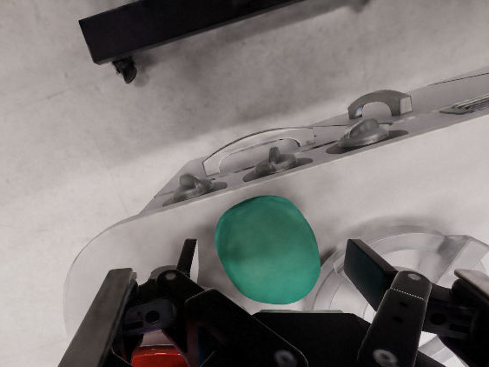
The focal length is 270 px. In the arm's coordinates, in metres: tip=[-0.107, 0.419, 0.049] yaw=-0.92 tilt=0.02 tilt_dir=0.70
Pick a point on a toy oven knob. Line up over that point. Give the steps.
Toy oven knob: at (356, 136)
Going straight down, the gripper lands at: (261, 228)
Error right in the picture: about 0.079 m
Error up in the picture: about 0.063 m
Picture right, in the arm's axes = (cos(yaw), sin(yaw)) = (cos(-0.92), sin(-0.92)) = (0.606, -0.796)
Picture up, in the arm's axes = (-sin(yaw), cos(yaw)) = (0.796, 0.606)
Move = error right * picture right + error up * picture up = 0.079 * (0.606, -0.796) + 0.063 * (0.796, 0.606) = (0.098, -0.025) m
New position = tip + move = (-0.107, 0.419) + (0.098, -0.025) = (-0.009, 0.394) m
Distance to move = sqrt(0.098^2 + (-0.025)^2) = 0.101 m
Lined up before the move (within 0.02 m)? 0.101 >= 0.02, so no
